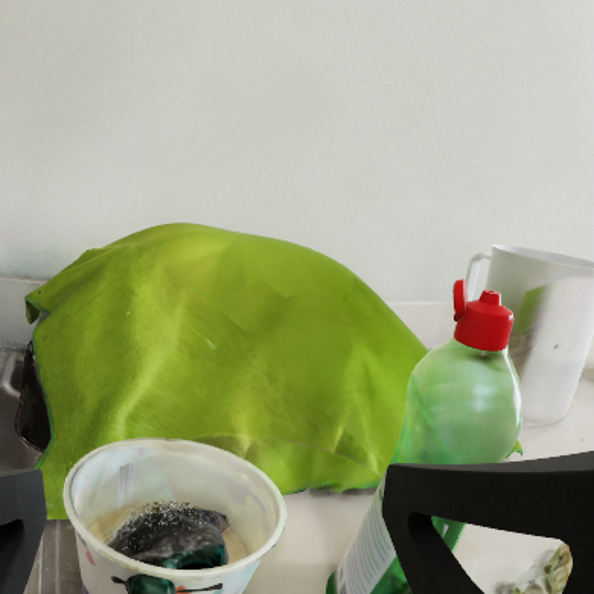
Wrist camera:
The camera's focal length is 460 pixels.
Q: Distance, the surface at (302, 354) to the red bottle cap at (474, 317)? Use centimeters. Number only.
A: 21.4
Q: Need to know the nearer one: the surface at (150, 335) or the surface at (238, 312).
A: surface at (150, 335)
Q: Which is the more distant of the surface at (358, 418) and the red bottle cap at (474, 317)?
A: surface at (358, 418)
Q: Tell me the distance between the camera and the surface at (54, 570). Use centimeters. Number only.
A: 22.8
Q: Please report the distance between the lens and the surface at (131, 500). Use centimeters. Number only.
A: 27.1
